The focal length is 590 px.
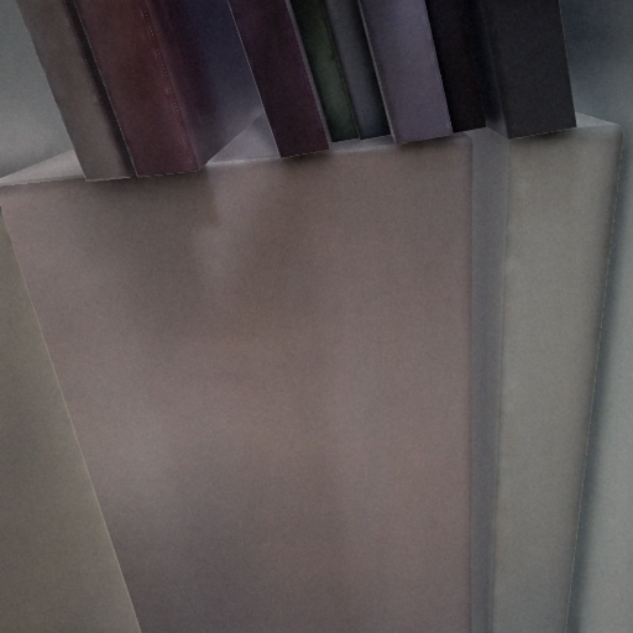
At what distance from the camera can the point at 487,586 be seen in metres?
0.201

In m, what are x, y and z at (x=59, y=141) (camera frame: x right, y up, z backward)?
(-0.084, 0.058, -0.195)

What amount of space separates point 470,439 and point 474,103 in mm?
94

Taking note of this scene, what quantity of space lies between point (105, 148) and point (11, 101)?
2.29 inches

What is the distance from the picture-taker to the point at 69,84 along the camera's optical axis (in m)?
0.128

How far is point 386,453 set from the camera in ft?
0.582

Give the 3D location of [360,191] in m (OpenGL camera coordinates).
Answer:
(0.011, 0.031, -0.145)

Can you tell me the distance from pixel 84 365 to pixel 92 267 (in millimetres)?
30

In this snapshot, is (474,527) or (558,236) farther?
(474,527)

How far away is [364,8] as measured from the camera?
127 mm

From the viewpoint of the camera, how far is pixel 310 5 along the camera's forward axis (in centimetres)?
13.7

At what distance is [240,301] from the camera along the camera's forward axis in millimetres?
158

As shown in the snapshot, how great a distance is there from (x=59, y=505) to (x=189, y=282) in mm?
75

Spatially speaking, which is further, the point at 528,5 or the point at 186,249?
the point at 186,249

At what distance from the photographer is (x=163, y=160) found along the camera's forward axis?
5.27 inches

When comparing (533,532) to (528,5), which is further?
(533,532)

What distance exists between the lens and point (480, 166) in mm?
167
